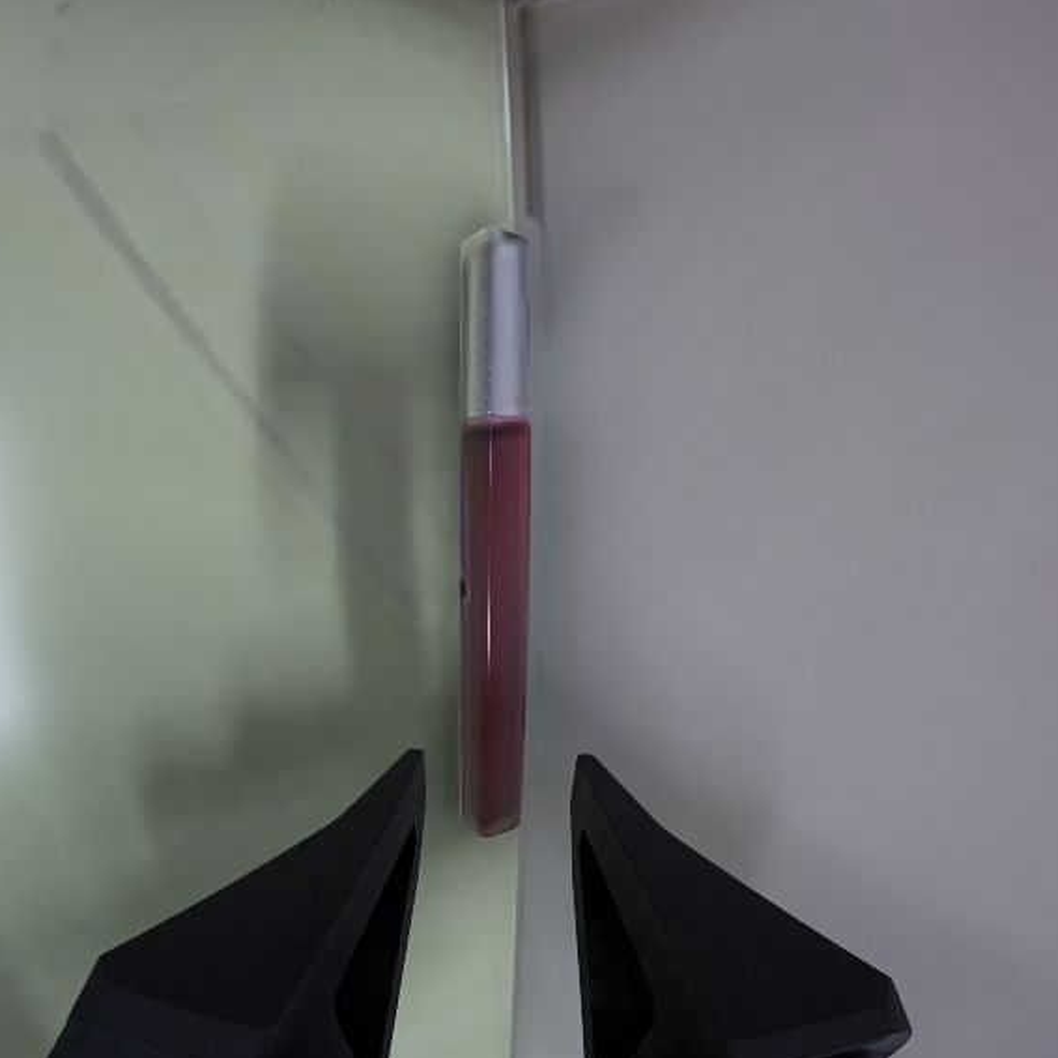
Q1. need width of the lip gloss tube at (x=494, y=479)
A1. Probably around 0.6 in.

